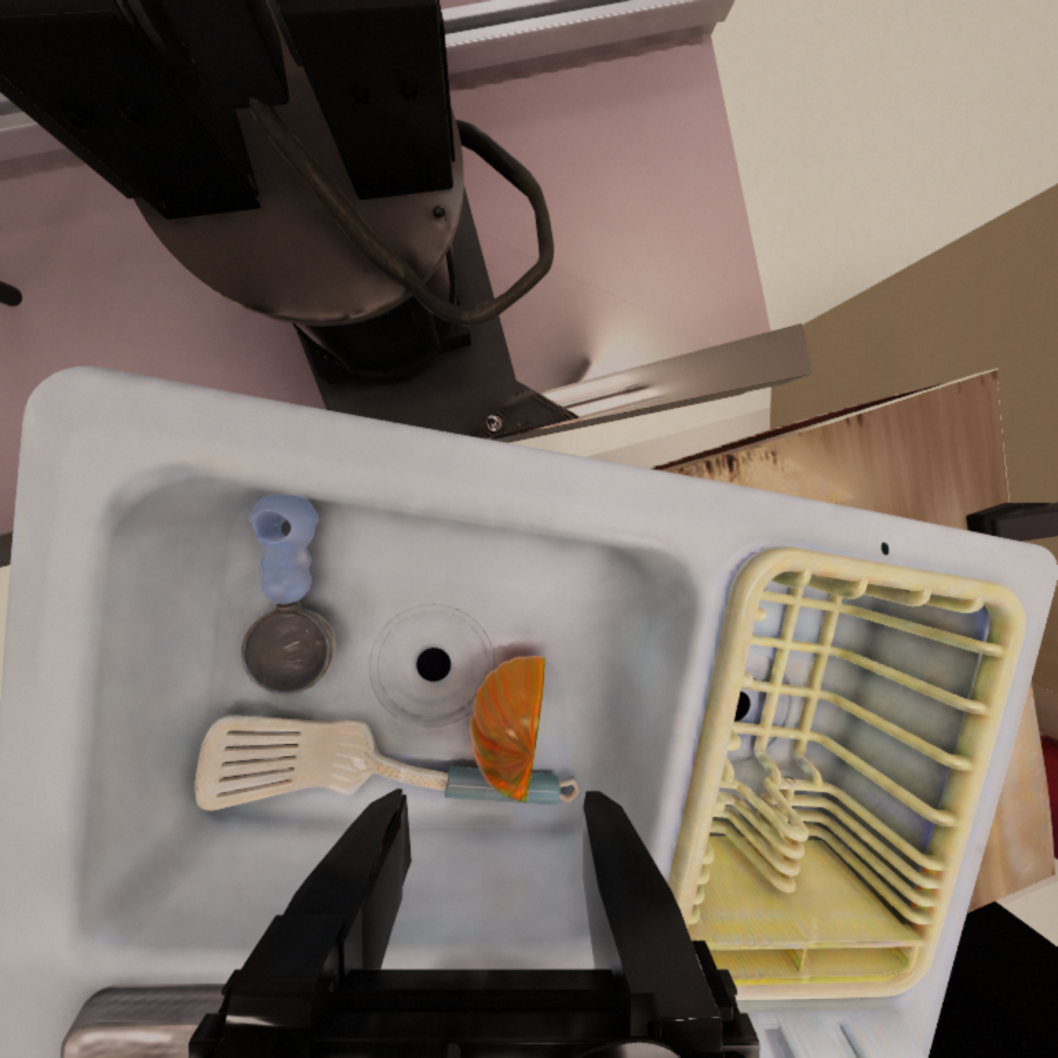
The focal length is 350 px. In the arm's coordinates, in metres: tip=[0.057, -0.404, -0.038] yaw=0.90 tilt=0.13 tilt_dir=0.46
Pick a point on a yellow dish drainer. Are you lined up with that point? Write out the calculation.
Yellow dish drainer: pixel (806, 923)
Where the gripper would land: (494, 743)
Error right in the picture ≈ 0.132 m
Error up in the picture ≈ -0.081 m
Picture right, in the arm's axes = (cos(yaw), sin(yaw)) = (cos(0.90), sin(0.90)) = (0.622, 0.783)
Picture up, in the arm's axes = (-sin(yaw), cos(yaw)) = (-0.783, 0.622)
Move = error right · picture right + error up · picture up = 0.132 · (0.622, 0.783) + (-0.081) · (-0.783, 0.622) = (0.146, 0.053) m
Goal = tip + move = (0.057, -0.404) + (0.146, 0.053) = (0.203, -0.351) m
Length of the move = √(0.146² + 0.053²) = 0.155 m
Lined up (within 0.02 m)? 0.155 ≥ 0.02, so no
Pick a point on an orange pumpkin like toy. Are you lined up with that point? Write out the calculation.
Orange pumpkin like toy: pixel (510, 707)
Where the gripper would land: (494, 743)
Error right in the picture ≈ 0.007 m
Error up in the picture ≈ 0.014 m
Picture right, in the arm's axes = (cos(yaw), sin(yaw)) = (cos(0.90), sin(0.90)) = (0.622, 0.783)
Picture up, in the arm's axes = (-sin(yaw), cos(yaw)) = (-0.783, 0.622)
Move = error right · picture right + error up · picture up = 0.007 · (0.622, 0.783) + 0.014 · (-0.783, 0.622) = (-0.007, 0.014) m
Goal = tip + move = (0.057, -0.404) + (-0.007, 0.014) = (0.050, -0.390) m
Length of the move = √((-0.007)² + 0.014²) = 0.016 m
Lined up (within 0.02 m)? 0.016 < 0.02, so yes
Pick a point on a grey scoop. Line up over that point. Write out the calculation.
Grey scoop: pixel (273, 660)
Where the gripper would land: (494, 743)
Error right in the picture ≈ -0.103 m
Error up in the picture ≈ 0.025 m
Picture right, in the arm's axes = (cos(yaw), sin(yaw)) = (cos(0.90), sin(0.90)) = (0.622, 0.783)
Picture up, in the arm's axes = (-sin(yaw), cos(yaw)) = (-0.783, 0.622)
Move = error right · picture right + error up · picture up = -0.103 · (0.622, 0.783) + 0.025 · (-0.783, 0.622) = (-0.084, -0.065) m
Goal = tip + move = (0.057, -0.404) + (-0.084, -0.065) = (-0.027, -0.469) m
Length of the move = √((-0.084)² + (-0.065)²) = 0.106 m
Lined up already (within 0.02 m)? 0.106 ≥ 0.02, so no
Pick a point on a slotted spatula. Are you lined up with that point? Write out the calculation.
Slotted spatula: pixel (317, 763)
Where the gripper would land: (494, 743)
Error right in the picture ≈ -0.090 m
Error up in the picture ≈ -0.032 m
Picture right, in the arm's axes = (cos(yaw), sin(yaw)) = (cos(0.90), sin(0.90)) = (0.622, 0.783)
Picture up, in the arm's axes = (-sin(yaw), cos(yaw)) = (-0.783, 0.622)
Move = error right · picture right + error up · picture up = -0.090 · (0.622, 0.783) + (-0.032) · (-0.783, 0.622) = (-0.031, -0.090) m
Goal = tip + move = (0.057, -0.404) + (-0.031, -0.090) = (0.026, -0.494) m
Length of the move = √((-0.031)² + (-0.090)²) = 0.095 m
Lined up (within 0.02 m)? 0.095 ≥ 0.02, so no
